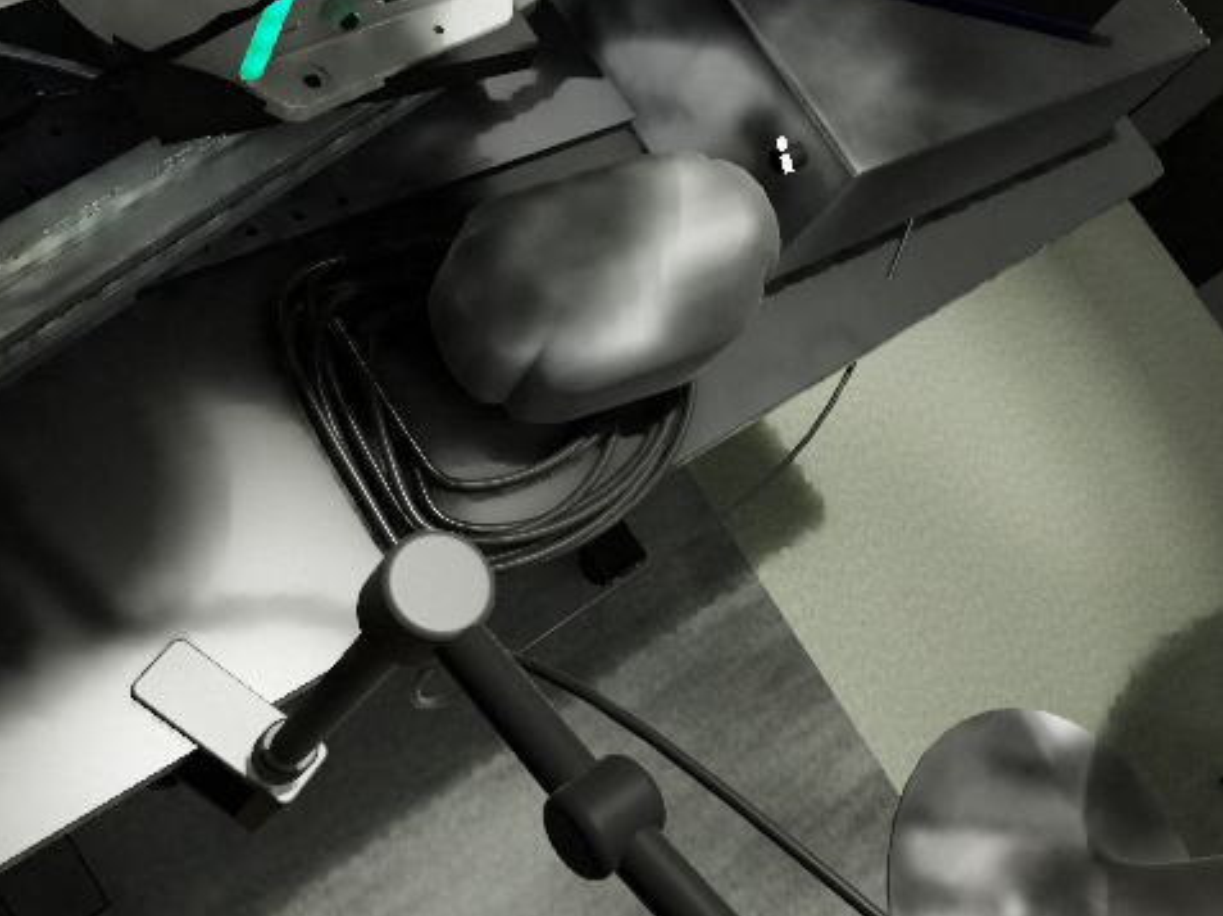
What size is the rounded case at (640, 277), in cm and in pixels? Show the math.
Real size ≈ 16.9 cm
Edges: (433, 334), (778, 240)
Size in pixels = √((778 - 433)² + (334 - 240)²) = 358 px
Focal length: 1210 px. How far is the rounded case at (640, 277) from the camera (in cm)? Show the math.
Distance = focal length · real size / size in pixels = 1210 · 16.9 / 358 = 57.1 cm
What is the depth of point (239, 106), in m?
0.53
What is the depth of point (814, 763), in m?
1.66
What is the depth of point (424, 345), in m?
0.60
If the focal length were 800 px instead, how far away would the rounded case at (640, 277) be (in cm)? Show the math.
Distance = focal length · real size / size in pixels = 800 · 16.9 / 358 = 37.8 cm
